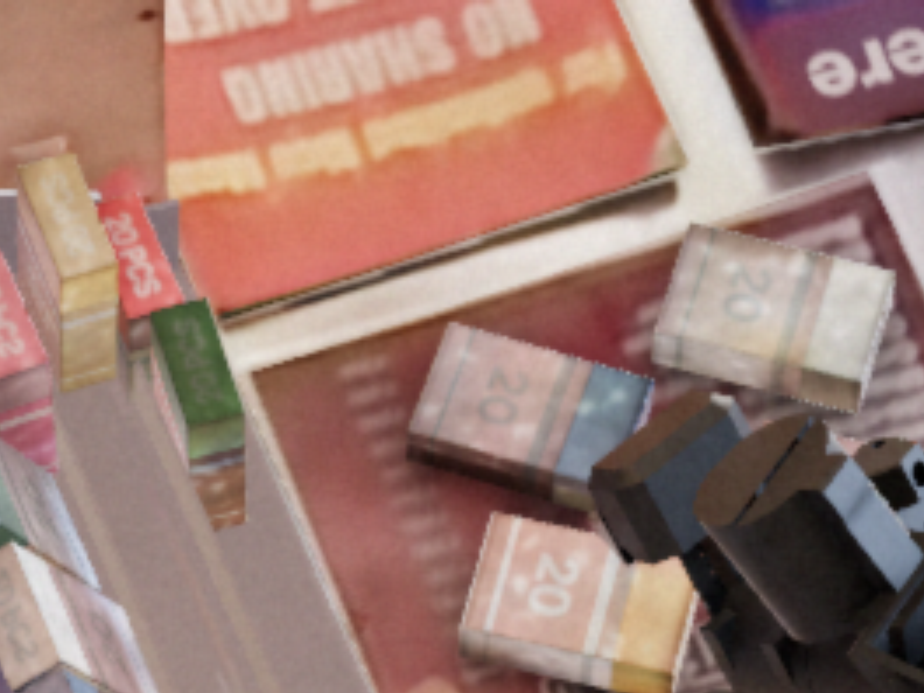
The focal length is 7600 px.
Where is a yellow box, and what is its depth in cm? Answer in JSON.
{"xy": [50, 239], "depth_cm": 291.2}
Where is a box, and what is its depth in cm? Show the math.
Pixel: (778, 320)
Opposite edges: (668, 291), (877, 343)
Span in the image = √((877 - 668)² + (343 - 291)²) = 215 px
Real span ≈ 8.5 cm
Depth = focal length · real span / span in the image = 7600 · 8.5 / 215 = 300.5 cm
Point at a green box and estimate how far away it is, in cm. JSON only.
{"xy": [215, 446], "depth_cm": 291.6}
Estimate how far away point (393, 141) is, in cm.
307.7
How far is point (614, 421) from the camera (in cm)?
298.9
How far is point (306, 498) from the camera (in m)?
2.998
